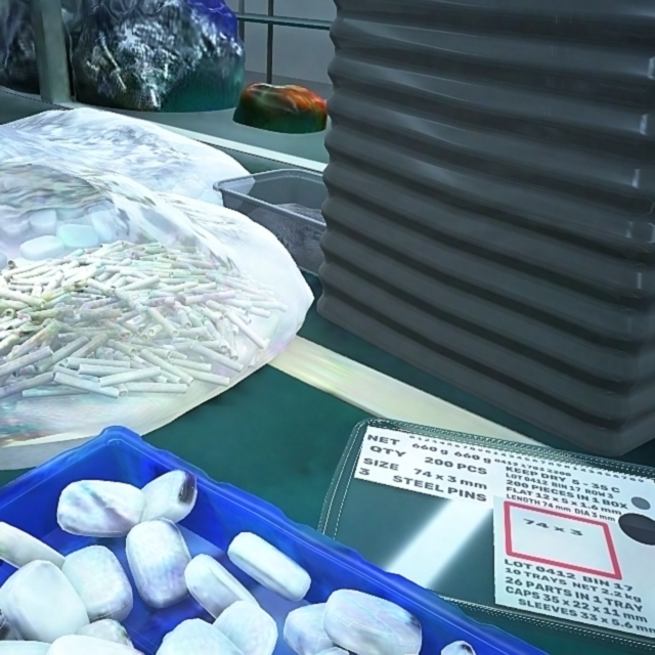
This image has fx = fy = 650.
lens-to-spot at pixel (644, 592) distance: 0.269 m
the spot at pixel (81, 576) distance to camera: 0.245 m
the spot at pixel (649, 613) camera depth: 0.259 m
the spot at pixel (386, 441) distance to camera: 0.350 m
